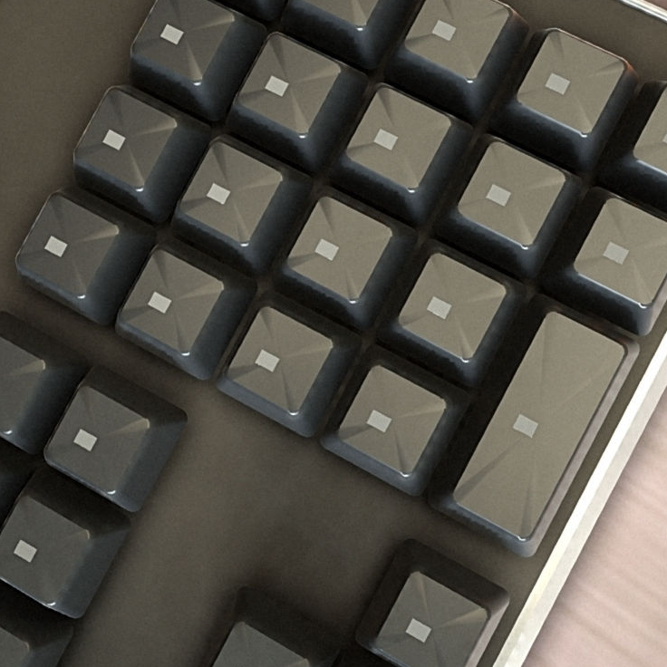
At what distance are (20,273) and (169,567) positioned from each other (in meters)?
0.053

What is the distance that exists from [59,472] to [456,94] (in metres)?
0.089

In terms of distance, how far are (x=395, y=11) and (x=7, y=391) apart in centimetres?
8.5

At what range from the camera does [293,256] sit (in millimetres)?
165

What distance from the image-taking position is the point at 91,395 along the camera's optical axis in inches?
6.56

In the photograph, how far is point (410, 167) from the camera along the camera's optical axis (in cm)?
16.5

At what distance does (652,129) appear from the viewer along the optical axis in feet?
0.530

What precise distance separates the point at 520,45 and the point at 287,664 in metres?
0.102

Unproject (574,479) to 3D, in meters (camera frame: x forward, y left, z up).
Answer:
(0.173, -0.038, -0.023)

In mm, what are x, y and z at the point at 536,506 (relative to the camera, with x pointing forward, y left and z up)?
(159, -29, -25)

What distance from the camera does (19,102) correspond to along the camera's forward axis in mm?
188

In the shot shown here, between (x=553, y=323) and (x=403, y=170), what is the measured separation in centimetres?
3.2

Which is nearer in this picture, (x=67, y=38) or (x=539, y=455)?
(x=539, y=455)

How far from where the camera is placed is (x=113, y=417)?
0.544 ft

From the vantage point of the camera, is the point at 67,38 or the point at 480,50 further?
the point at 67,38

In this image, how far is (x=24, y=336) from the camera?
17.2 cm

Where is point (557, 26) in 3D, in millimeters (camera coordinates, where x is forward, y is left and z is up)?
(179, -37, 50)

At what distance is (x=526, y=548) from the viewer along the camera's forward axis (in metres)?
0.163

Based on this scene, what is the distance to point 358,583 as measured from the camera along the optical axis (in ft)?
0.575

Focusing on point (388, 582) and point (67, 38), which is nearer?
point (388, 582)

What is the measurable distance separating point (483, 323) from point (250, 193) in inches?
1.59
